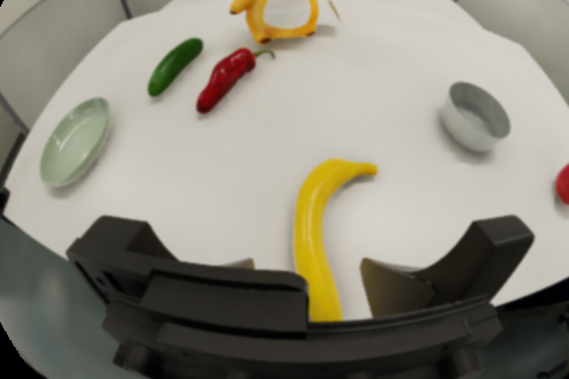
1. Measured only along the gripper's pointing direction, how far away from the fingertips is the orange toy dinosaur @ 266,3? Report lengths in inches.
13.3in
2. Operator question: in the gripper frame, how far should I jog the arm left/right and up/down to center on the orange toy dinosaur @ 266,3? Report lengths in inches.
Left by 2.7in and up by 9.0in
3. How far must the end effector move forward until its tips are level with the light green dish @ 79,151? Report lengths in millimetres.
165mm
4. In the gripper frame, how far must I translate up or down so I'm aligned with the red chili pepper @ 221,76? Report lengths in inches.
Up by 4.0in
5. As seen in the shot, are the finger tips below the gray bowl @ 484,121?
Yes
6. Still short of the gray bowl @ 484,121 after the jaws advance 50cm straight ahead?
No
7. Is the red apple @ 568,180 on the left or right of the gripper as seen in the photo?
Right
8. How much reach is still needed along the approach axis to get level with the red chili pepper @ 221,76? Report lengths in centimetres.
24.0cm
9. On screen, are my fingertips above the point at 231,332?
Yes
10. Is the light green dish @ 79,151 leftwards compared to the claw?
Yes
